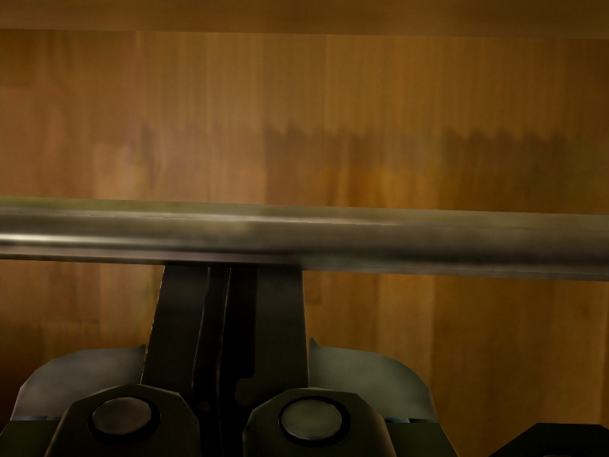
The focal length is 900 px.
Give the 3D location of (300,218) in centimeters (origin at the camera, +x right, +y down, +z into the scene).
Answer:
(0.0, -0.1, 9.5)

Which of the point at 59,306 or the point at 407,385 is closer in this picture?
the point at 407,385

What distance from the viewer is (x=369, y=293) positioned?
0.899 metres

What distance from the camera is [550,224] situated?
0.094m

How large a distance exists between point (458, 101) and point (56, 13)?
76.5 cm

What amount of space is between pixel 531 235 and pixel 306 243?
2.3 centimetres

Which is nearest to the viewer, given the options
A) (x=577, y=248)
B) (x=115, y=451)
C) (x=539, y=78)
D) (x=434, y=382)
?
(x=115, y=451)

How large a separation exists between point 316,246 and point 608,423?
2.931 feet

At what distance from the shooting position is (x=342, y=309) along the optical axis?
0.903m

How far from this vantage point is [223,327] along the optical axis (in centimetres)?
8.9

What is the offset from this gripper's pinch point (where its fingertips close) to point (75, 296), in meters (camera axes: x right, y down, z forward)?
(-0.226, 0.063, 0.795)

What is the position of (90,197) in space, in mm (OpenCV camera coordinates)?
(-215, -31, 893)

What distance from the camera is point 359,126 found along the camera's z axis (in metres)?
0.870

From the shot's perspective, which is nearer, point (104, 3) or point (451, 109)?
point (104, 3)

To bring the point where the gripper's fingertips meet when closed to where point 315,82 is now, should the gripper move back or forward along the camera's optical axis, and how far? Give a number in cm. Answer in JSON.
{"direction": "forward", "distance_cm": 74.7}

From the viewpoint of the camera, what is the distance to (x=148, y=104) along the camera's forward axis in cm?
87.5

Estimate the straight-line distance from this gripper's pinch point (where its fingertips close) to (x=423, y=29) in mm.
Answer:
67

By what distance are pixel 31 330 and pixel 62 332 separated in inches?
1.29

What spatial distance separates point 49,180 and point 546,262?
2.782 feet

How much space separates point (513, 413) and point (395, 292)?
17.3cm

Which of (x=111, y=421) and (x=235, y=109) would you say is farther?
(x=235, y=109)

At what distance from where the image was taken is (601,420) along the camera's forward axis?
0.912 m

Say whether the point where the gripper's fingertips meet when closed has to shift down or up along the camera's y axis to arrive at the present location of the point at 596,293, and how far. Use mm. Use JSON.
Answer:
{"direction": "down", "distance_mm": 56}

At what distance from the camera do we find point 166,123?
877 millimetres

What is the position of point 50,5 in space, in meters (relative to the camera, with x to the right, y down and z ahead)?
(-0.031, -0.027, 0.107)

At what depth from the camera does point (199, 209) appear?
96mm

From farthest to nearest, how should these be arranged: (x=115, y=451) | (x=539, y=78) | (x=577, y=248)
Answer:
(x=539, y=78)
(x=577, y=248)
(x=115, y=451)
